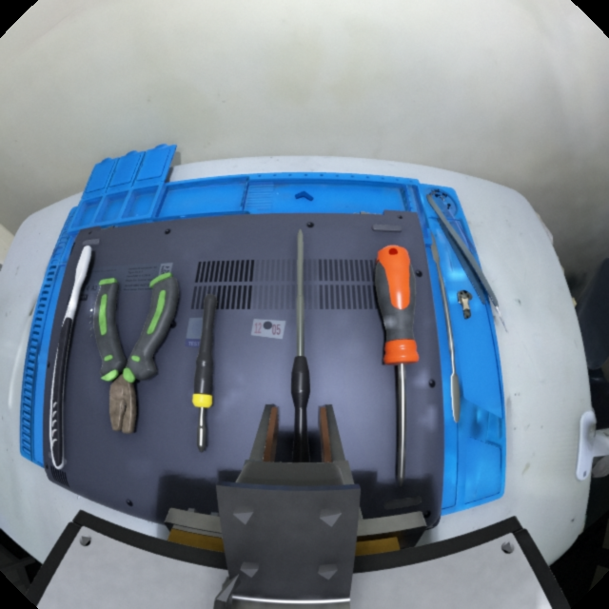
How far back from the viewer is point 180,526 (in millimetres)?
60

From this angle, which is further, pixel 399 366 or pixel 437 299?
pixel 437 299

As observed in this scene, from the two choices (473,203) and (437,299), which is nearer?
(437,299)

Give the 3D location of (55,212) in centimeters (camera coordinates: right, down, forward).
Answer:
(-35.0, -12.9, 26.6)

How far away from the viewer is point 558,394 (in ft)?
0.594

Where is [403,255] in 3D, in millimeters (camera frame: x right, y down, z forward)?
(66, -33, 175)

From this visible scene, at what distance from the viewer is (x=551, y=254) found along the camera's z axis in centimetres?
23.7

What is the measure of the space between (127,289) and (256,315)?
113mm

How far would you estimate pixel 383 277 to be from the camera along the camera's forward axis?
0.569ft

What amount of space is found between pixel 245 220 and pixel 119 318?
0.131m

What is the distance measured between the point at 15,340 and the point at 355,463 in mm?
381

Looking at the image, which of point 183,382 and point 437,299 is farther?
point 437,299

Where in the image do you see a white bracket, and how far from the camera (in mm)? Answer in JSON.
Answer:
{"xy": [588, 426], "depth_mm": 156}

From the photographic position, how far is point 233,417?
0.163 m

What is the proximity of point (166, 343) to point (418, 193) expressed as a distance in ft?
0.871

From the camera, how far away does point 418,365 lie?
0.175 meters

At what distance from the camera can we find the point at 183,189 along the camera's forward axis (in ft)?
0.851

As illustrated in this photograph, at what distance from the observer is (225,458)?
0.154 meters
